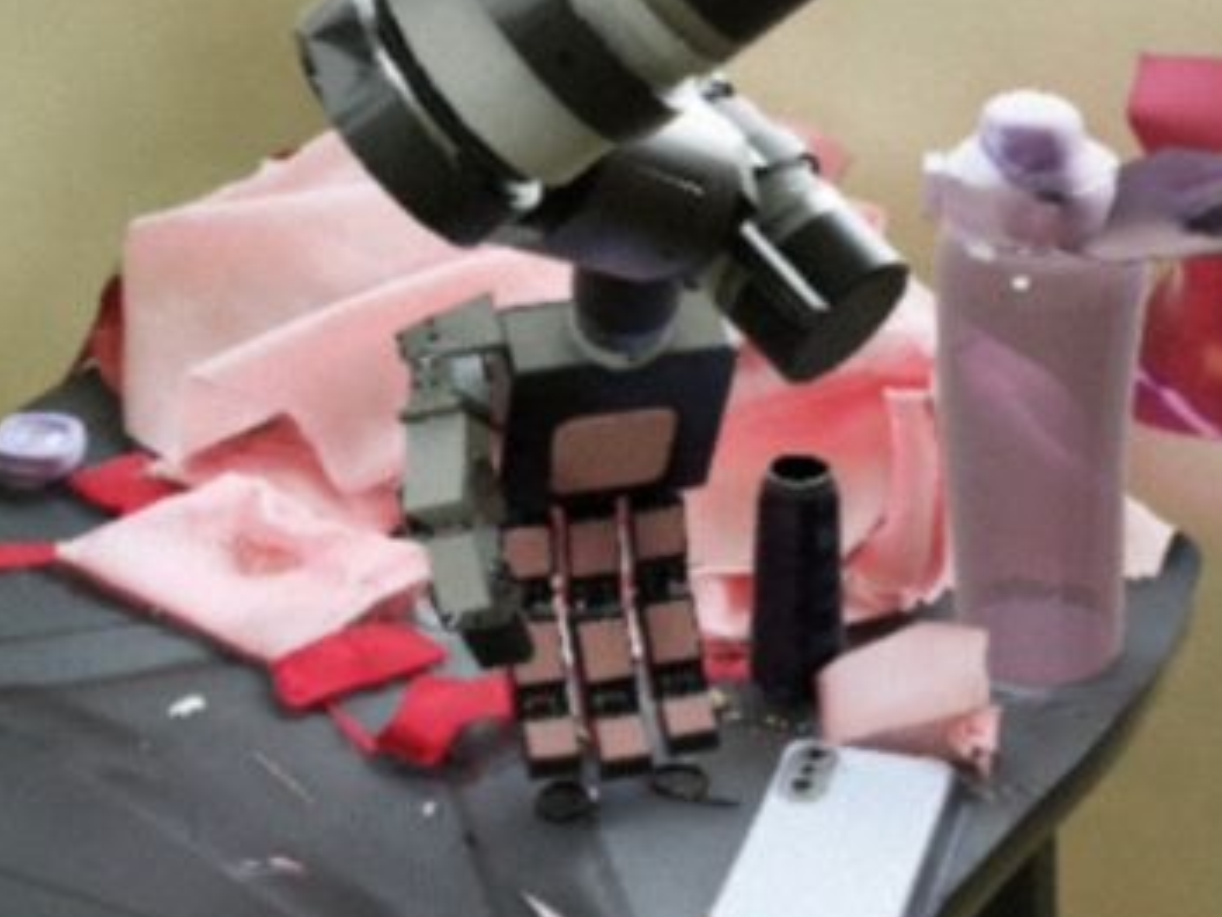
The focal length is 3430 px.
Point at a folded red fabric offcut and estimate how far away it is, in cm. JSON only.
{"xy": [453, 703], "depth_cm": 174.7}
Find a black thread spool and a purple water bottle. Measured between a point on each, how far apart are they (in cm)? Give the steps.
Black thread spool: pixel (803, 585), depth ≈ 175.1 cm
Purple water bottle: pixel (1043, 564), depth ≈ 177.0 cm
Gap in the image plane ≈ 12.4 cm
Depth gap = 177.0 - 175.1 = 1.9 cm
Distance = √(gap in the image plane² + depth gap²) = √(12.4² + 1.9²) = 12.5 cm
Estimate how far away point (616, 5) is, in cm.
107.9
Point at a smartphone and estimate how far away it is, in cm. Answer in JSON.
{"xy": [876, 831], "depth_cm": 166.9}
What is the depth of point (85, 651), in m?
1.839
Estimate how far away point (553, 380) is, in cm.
155.6
